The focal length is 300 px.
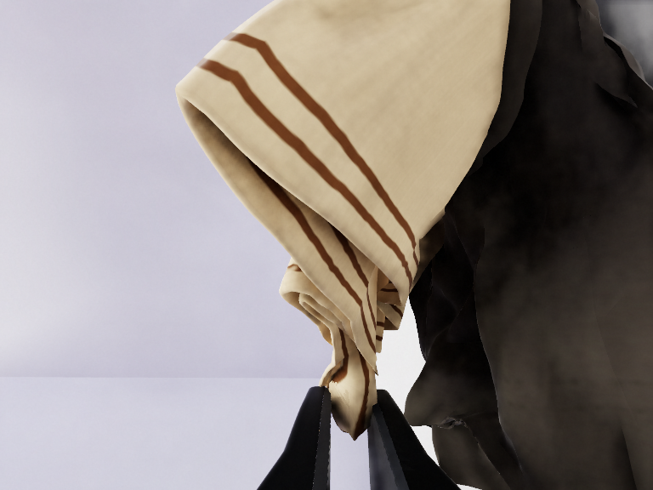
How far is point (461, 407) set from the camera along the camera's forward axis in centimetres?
9.4

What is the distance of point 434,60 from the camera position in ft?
0.118

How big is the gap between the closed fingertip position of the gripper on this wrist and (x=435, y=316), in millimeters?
54

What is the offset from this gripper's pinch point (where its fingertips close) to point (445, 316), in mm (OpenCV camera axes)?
(39, -27, 28)

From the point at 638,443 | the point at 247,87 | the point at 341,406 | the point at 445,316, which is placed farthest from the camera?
the point at 445,316

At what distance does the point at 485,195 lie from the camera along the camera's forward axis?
0.077 metres

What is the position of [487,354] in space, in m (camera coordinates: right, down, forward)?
(0.038, 0.026, 0.070)

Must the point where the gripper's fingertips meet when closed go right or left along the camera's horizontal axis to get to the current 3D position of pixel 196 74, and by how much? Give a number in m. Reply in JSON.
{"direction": "left", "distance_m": 0.018}

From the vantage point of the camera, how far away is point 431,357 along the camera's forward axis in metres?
0.105

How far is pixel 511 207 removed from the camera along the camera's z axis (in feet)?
0.237

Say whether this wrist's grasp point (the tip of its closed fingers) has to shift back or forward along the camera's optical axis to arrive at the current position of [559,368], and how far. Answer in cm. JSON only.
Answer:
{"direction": "back", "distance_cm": 2.7}

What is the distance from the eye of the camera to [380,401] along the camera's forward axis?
0.251 feet

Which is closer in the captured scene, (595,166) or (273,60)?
(273,60)

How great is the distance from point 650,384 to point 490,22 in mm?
61

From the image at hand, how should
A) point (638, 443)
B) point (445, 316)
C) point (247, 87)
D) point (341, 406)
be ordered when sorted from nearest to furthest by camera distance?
point (247, 87) < point (638, 443) < point (341, 406) < point (445, 316)

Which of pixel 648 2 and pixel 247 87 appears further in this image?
pixel 648 2

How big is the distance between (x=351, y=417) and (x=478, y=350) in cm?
4.6

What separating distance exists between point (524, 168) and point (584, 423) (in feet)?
0.168

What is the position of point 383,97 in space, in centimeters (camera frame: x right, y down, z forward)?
(0.7, -1.7, 3.4)

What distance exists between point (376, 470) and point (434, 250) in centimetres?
6.4

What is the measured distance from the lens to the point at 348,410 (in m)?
0.073

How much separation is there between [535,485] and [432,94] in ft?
0.242

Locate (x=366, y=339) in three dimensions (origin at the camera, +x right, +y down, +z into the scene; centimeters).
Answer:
(0.9, 2.1, 6.6)

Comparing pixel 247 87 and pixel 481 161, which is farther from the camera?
pixel 481 161

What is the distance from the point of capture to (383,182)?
0.130 feet

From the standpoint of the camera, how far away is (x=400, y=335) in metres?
0.256

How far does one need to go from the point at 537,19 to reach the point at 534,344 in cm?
5.6
